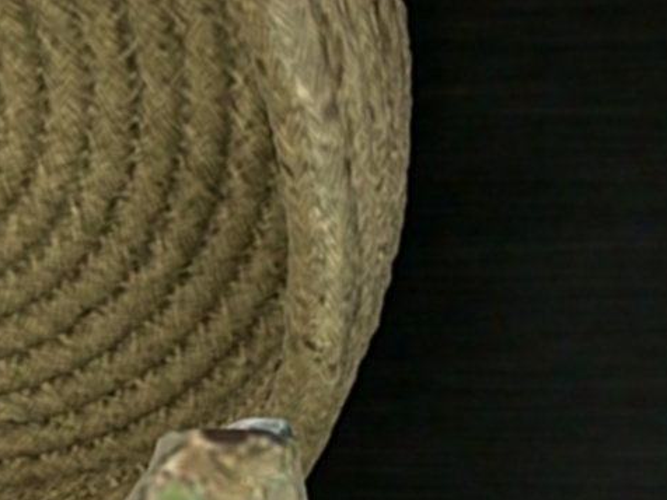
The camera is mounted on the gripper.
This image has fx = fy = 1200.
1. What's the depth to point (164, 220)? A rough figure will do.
20 cm
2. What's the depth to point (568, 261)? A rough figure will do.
20 cm
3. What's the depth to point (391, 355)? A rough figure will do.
22 cm
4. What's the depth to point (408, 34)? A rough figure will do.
18 cm
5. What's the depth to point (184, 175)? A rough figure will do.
20 cm
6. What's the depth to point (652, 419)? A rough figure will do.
21 cm
